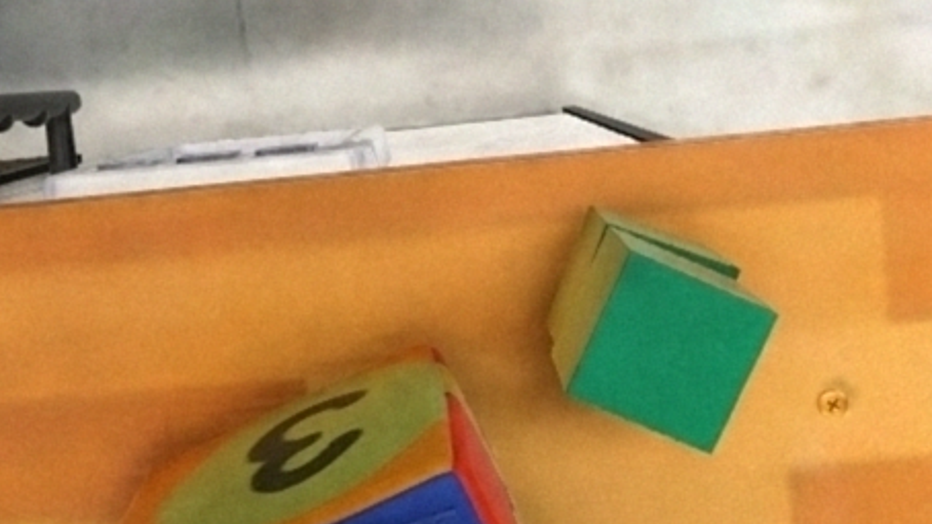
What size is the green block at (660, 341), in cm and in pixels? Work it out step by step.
True size ≈ 3.7 cm
Edge pixels: (575, 302), (746, 381)
Size in pixels = sqrt((746 - 575)^2 + (381 - 302)^2) = 188 px
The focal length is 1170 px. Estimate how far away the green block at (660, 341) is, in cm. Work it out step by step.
Distance from the camera = focal length * true size / size in pixels = 1170 * 3.7 / 188 = 23.0 cm
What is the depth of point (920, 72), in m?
0.82
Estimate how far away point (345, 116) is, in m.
0.85
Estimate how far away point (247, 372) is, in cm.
27.7
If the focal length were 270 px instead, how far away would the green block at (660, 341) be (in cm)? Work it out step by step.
Distance from the camera = focal length * true size / size in pixels = 270 * 3.7 / 188 = 5.3 cm
